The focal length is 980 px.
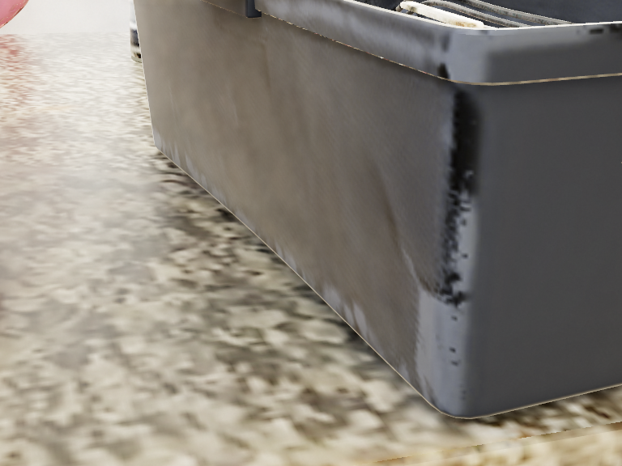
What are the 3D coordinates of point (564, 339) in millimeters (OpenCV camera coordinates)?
(64, 27, 248)

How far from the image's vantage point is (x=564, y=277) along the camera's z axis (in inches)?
9.39

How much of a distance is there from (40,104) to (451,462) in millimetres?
412

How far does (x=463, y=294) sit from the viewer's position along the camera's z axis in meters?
0.23

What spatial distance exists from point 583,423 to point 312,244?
0.10 meters

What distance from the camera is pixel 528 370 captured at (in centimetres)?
24.7

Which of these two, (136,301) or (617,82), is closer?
(617,82)

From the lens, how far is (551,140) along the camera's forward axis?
219mm

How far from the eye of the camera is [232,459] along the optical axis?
0.760 ft

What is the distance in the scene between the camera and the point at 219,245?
14.34 inches

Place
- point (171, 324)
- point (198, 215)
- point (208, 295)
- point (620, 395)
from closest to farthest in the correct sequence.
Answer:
point (620, 395), point (171, 324), point (208, 295), point (198, 215)

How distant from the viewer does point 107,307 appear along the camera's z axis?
1.019 feet

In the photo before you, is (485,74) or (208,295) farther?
(208,295)

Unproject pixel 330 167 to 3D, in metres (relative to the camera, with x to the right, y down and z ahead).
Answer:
(0.006, -0.019, 0.284)

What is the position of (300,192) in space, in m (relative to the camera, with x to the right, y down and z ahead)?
(-0.003, -0.013, 0.311)

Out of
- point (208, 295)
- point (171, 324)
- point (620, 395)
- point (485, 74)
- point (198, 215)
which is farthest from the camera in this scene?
point (198, 215)

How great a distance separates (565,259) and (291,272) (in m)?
0.12

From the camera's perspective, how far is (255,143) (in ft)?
1.13

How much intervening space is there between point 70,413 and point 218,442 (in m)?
0.04

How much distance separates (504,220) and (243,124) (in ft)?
0.49

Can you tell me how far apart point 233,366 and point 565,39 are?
0.13 metres

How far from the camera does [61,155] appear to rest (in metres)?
0.47

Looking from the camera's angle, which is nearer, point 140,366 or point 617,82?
point 617,82
